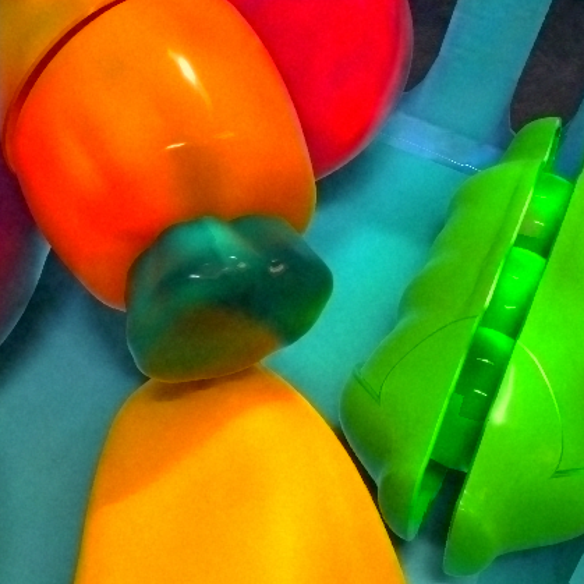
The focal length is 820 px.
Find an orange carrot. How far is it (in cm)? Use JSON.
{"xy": [183, 190], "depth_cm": 8.7}
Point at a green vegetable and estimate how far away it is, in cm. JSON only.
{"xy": [549, 410], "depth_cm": 10.0}
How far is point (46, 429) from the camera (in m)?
0.123
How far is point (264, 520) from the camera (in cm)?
7.6
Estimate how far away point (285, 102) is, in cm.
9.8
